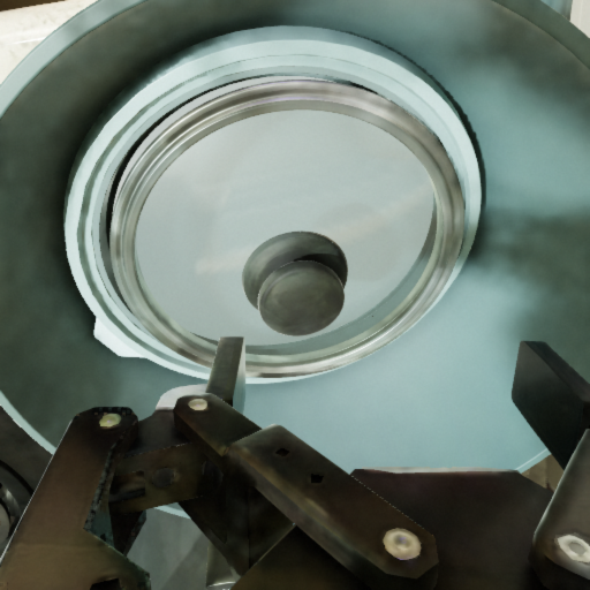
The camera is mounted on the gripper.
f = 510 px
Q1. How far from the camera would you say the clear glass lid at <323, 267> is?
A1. 9.6 in

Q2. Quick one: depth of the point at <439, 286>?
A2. 12.0 in

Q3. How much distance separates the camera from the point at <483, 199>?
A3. 11.2 in

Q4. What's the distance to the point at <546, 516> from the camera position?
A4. 3.2 in

